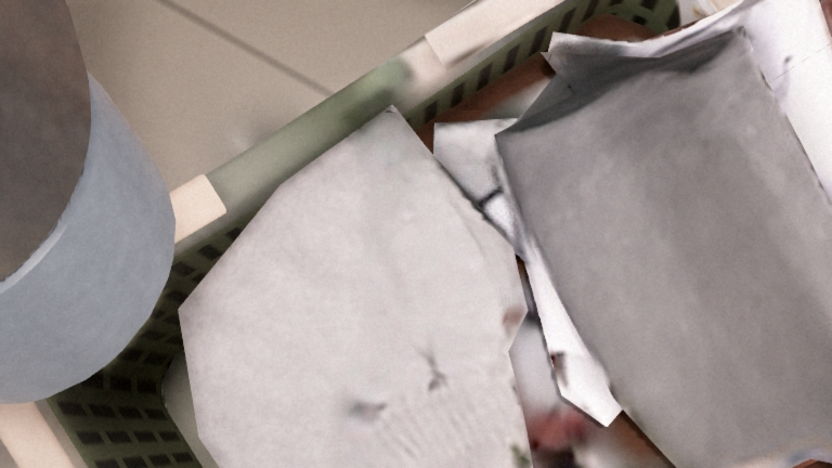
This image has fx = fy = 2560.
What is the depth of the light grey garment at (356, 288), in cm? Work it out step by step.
Physical span ≈ 14.6 cm
Opposite edges: (190, 294), (521, 284)
Span in the image = √((521 - 190)² + (294 - 284)²) = 331 px
Depth = focal length · physical span / span in the image = 2560 · 14.6 / 331 = 112.9 cm
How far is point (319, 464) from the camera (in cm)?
110.0
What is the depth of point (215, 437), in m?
1.108
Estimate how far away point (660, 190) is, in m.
1.086
